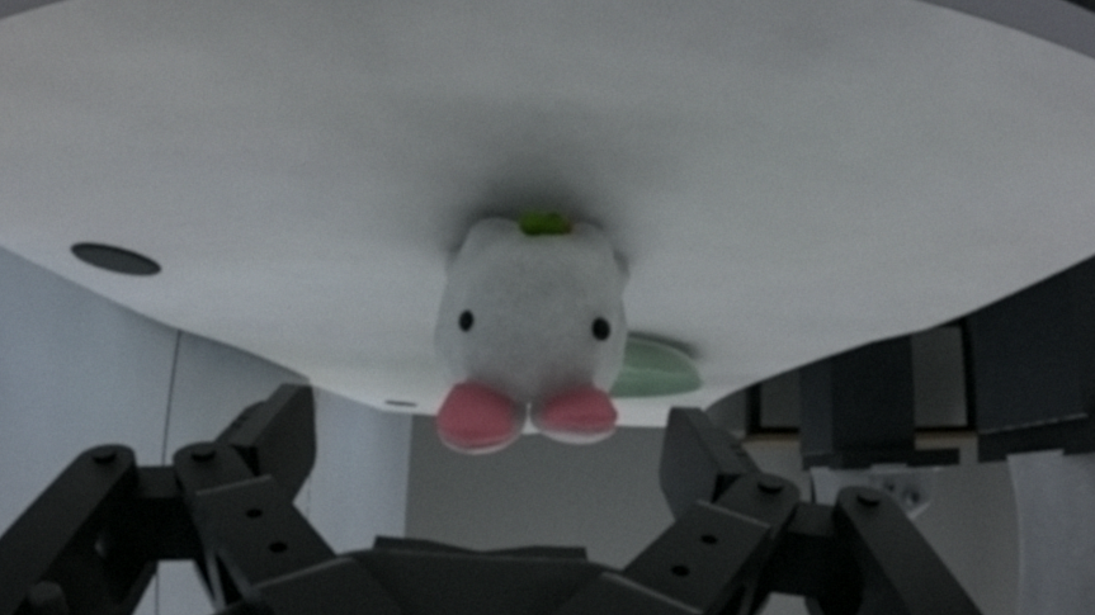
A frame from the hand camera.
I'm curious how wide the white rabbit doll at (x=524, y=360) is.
7.3 centimetres.
